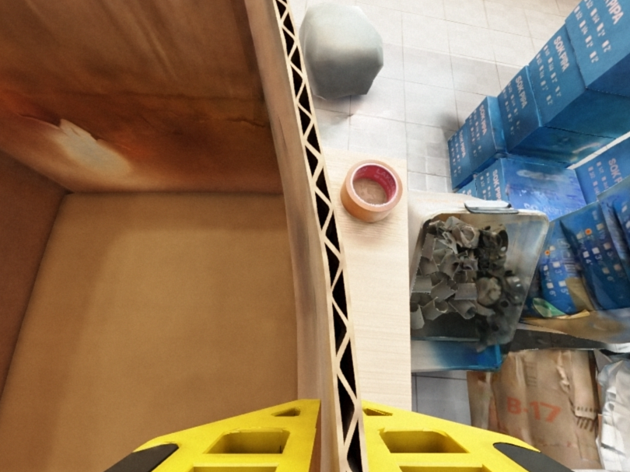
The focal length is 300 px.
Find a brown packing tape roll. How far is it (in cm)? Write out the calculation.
Location: (375, 215)
Edge pixels: (357, 219), (385, 163)
Size in pixels = √((385 - 357)² + (219 - 163)²) = 63 px
True size ≈ 10.6 cm
Depth = focal length · true size / size in pixels = 300 · 10.6 / 63 = 50.5 cm
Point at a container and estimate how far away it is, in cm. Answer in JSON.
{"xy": [488, 272], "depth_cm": 98.0}
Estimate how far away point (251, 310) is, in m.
0.349
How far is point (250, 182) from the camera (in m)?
0.372
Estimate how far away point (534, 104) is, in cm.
107.0
